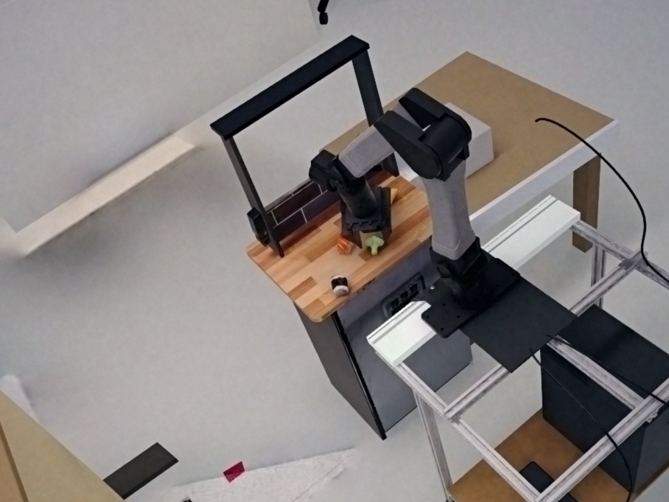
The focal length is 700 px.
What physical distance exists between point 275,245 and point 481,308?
47.6cm

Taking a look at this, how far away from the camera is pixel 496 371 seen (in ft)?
4.098

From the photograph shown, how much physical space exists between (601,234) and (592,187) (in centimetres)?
60.1

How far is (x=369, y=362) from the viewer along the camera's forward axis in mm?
1654

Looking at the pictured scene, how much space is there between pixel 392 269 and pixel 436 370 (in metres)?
0.467

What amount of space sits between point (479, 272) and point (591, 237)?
0.957 feet

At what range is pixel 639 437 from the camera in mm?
1309

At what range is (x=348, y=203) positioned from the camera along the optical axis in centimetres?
137.4

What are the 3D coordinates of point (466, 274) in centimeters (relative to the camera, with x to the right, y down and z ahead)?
(24.1, 4.3, 129.3)

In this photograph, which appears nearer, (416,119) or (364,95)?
(416,119)

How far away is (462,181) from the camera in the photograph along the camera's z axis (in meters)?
1.131

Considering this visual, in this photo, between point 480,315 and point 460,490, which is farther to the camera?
point 460,490

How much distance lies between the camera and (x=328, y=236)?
5.168ft

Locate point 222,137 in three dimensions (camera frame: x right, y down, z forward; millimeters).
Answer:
(-213, -215, 1331)

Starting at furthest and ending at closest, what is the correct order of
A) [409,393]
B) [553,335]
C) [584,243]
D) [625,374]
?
[584,243] → [409,393] → [625,374] → [553,335]

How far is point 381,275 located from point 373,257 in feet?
0.158

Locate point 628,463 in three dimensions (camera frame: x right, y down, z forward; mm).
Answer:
(587, 423, 1410)

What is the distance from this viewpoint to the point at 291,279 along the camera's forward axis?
1517 millimetres

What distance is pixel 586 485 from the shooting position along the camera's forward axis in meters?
1.529

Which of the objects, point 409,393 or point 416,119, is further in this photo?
point 409,393

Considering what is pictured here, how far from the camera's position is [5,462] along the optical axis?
48.08 inches

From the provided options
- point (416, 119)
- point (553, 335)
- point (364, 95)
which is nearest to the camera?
point (416, 119)

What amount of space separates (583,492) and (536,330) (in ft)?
1.585
